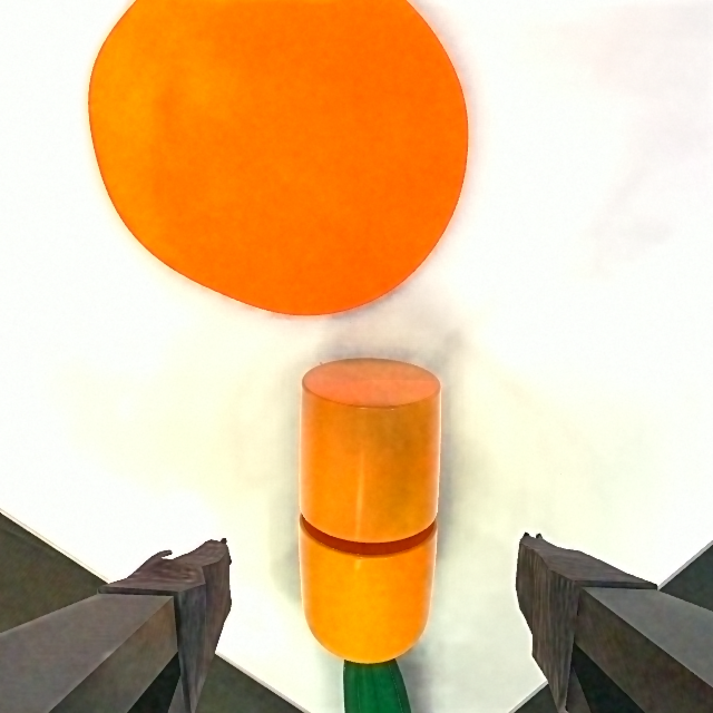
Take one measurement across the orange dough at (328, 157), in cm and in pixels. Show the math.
Actual size ≈ 8.9 cm
Edge pixels: (95, 157), (466, 157)
Size in pixels = 466 - 95 = 371 px
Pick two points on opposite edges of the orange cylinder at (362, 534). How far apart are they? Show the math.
Actual size ≈ 3.6 cm
Edge pixels: (298, 534), (436, 536)
Size in pixels = sqrt((436 - 298)^2 + (536 - 534)^2) = 138 px
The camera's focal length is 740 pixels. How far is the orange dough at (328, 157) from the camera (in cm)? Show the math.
Depth = focal length * actual size / size in pixels = 740 * 8.9 / 371 = 17.8 cm
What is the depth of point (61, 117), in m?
0.180
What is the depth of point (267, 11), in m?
0.165
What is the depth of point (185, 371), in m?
0.201
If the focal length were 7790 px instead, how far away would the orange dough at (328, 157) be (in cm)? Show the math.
Depth = focal length * actual size / size in pixels = 7790 * 8.9 / 371 = 186.9 cm
